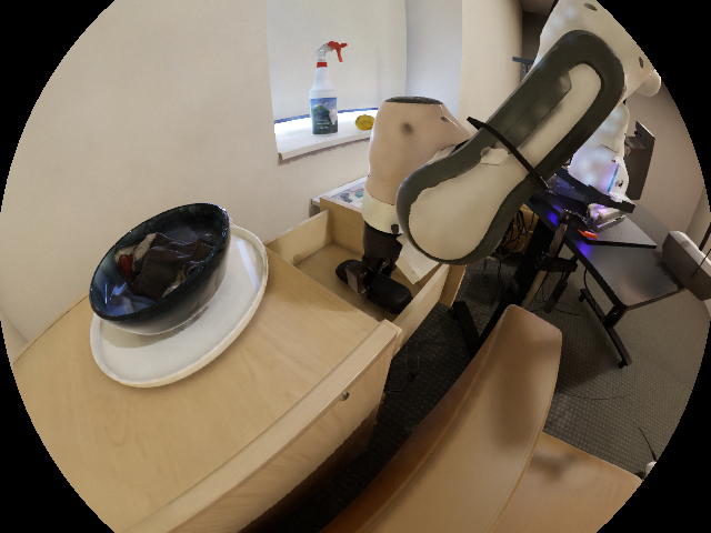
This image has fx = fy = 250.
Estimate how far from the lens the spray bottle near x=328, y=117 is. Answer in cm. -> about 66 cm
How far is point x=548, y=82 away from the spray bottle near x=328, y=117? Answer in cm. -> about 69 cm
How much distance separates the camera from point x=197, y=419? Answer in cm. -> about 14 cm
Is point x=556, y=352 nearer than 34 cm to the camera or not? -> yes
What is the distance between the camera and point x=548, y=82? Answer in cm. -> about 9 cm
What's the depth to point x=568, y=120? Answer in cm. -> about 10 cm
At what distance from the camera does point x=233, y=355 appear? Answer in cm. -> about 19 cm
How far into the scene is point x=147, y=122, counting from the camera? Answer in cm. -> about 29 cm
